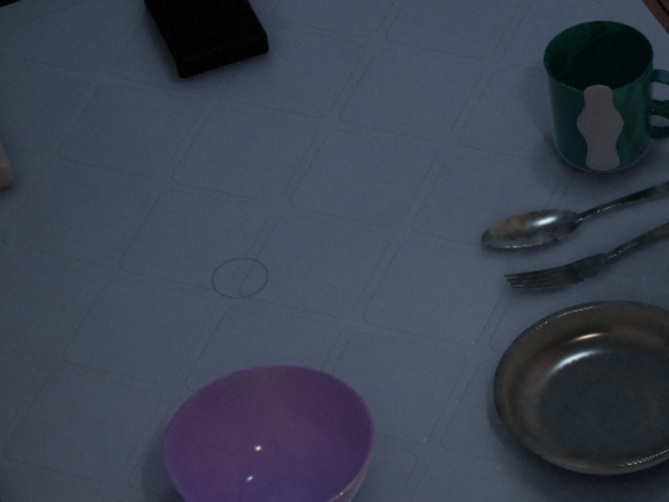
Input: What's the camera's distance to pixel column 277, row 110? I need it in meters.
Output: 2.7 m
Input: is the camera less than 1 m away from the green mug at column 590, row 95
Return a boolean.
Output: false
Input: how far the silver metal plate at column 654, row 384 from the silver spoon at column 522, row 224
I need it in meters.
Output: 0.2 m
